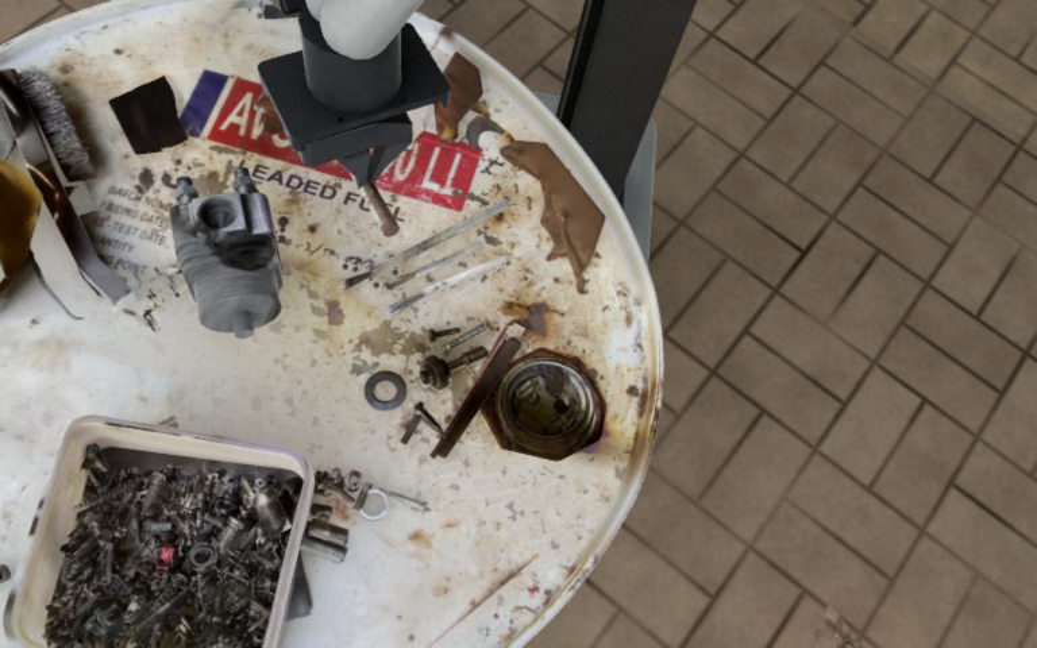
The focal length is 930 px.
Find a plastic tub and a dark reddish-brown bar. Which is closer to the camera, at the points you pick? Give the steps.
Plastic tub: pixel (29, 610), depth ~ 52.8 cm
Dark reddish-brown bar: pixel (451, 432), depth ~ 63.1 cm
Comparison: 52.8 < 63.1
Answer: plastic tub
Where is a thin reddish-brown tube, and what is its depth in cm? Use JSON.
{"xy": [390, 223], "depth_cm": 62.5}
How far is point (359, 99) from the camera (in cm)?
54.3
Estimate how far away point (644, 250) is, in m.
1.512
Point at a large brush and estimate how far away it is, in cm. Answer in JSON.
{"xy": [43, 108], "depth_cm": 69.0}
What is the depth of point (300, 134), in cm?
54.0
